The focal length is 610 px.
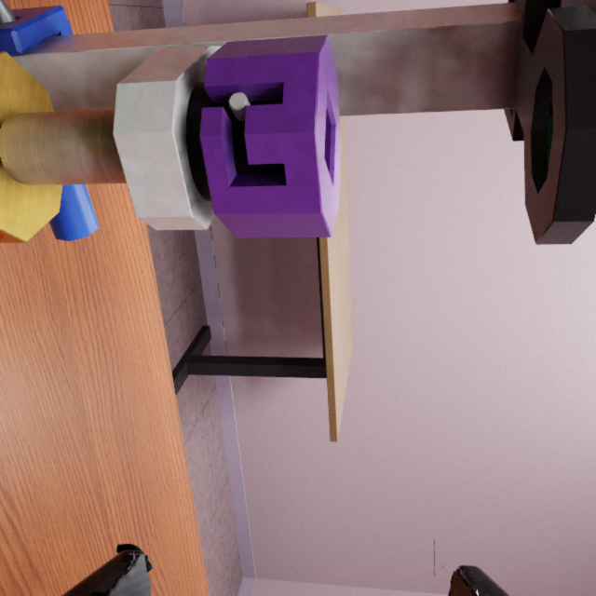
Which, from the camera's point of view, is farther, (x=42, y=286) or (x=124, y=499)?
(x=124, y=499)

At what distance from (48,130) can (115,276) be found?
0.385 m

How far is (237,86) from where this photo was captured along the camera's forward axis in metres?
0.125

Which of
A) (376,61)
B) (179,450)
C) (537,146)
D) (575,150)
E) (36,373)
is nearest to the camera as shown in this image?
(575,150)

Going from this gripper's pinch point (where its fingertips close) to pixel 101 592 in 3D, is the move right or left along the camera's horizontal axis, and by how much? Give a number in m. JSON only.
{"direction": "left", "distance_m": 0.023}

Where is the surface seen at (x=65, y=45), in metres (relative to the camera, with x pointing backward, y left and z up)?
(-0.195, 0.075, 0.081)

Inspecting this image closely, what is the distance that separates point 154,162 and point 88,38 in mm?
97

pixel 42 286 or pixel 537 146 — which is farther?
pixel 42 286

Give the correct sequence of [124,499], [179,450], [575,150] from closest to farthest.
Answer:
[575,150] → [124,499] → [179,450]

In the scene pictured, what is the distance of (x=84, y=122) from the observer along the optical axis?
0.469 ft

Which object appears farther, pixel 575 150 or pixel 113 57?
pixel 113 57

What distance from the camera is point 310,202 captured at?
12.8 cm

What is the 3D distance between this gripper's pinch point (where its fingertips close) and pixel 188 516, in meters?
0.649

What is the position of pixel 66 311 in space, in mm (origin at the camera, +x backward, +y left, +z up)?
(-441, 168, -10)

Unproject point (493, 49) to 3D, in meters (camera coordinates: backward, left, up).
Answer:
(-0.169, -0.054, 0.069)

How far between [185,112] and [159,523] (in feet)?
1.835

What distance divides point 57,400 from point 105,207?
16.2 centimetres

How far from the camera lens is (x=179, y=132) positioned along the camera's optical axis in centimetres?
13.0

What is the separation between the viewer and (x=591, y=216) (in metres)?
0.119

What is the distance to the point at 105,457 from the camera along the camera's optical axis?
0.500m

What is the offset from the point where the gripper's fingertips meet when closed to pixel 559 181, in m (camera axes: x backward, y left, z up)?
(-0.025, -0.049, 0.066)

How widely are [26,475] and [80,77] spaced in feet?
0.967

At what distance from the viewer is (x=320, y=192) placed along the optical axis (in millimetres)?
126

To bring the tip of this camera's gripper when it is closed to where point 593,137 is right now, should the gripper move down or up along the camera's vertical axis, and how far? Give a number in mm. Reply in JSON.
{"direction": "up", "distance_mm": 73}

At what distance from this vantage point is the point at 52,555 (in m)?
0.425

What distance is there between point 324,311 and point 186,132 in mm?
1955

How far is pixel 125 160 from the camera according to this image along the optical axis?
0.132m
